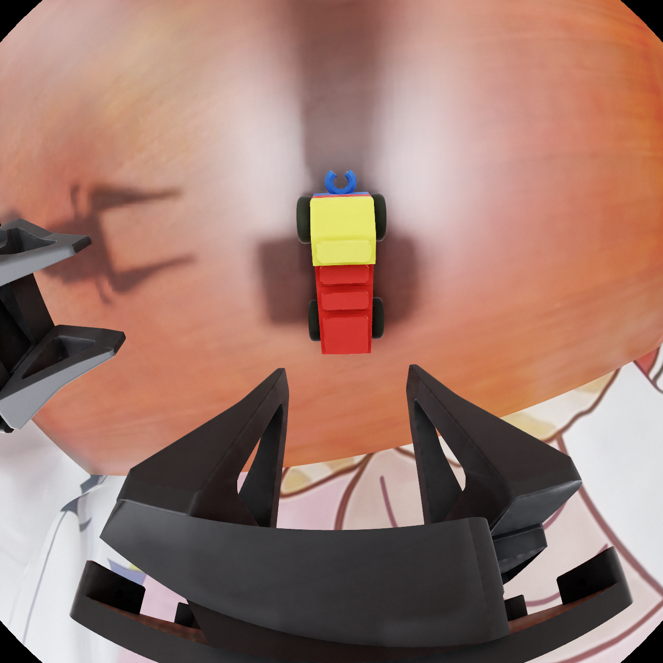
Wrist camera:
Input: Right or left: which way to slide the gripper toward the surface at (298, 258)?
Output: left
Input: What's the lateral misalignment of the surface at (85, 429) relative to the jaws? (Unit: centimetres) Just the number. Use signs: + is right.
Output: -37.5
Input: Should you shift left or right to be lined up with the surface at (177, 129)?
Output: left
